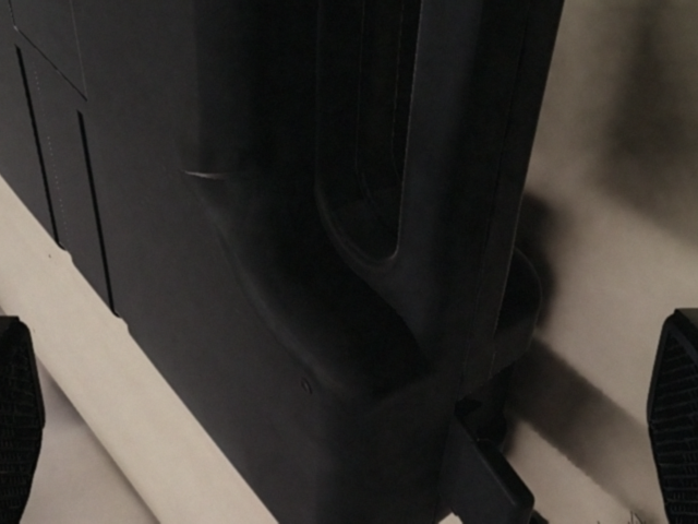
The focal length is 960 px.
Operator: What depth would a depth sensor at the camera report for point column 410, row 378 (mm)? Reply in plain English.
Robot: From the viewpoint of this photo, point column 410, row 378 is 189 mm away.
Operator: point column 119, row 131 further than 410 mm from cam
Answer yes or no.
Robot: No.
Operator: Out of point column 211, row 325 and point column 8, row 497, which is closer in? Reply in plain English.
Robot: Between point column 211, row 325 and point column 8, row 497, the lens is nearest to point column 8, row 497.
Operator: Compute the norm of the vector from point column 119, row 131 to point column 8, row 497. Measure in mm. Reply in plain English.
Robot: The distance from point column 119, row 131 to point column 8, row 497 is 108 mm.
